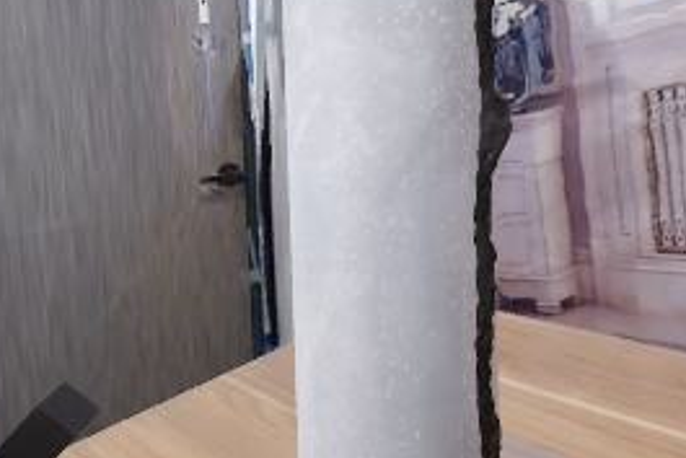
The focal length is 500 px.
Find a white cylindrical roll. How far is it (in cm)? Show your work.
Position in the image: (371, 345)
Edges: (292, 252), (496, 245)
Apparent span = √((496 - 292)² + (252 - 245)²) = 204 px
Actual span ≈ 4.1 cm
Distance = focal length · actual span / apparent span = 500 · 4.1 / 204 = 10.0 cm
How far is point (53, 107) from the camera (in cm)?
141.4
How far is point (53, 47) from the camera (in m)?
1.41
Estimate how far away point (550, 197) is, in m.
0.65
